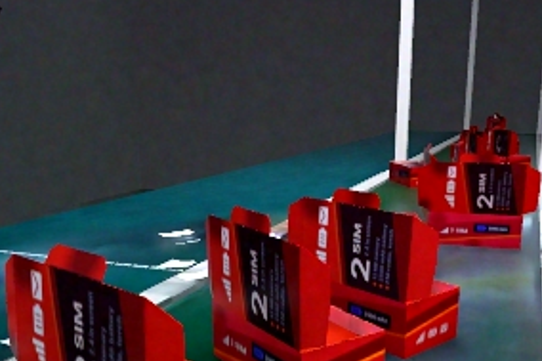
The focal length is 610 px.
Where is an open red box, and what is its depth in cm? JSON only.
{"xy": [462, 211], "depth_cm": 96.2}
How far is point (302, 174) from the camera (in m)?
1.796
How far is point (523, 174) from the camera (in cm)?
92.7
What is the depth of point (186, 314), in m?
0.669
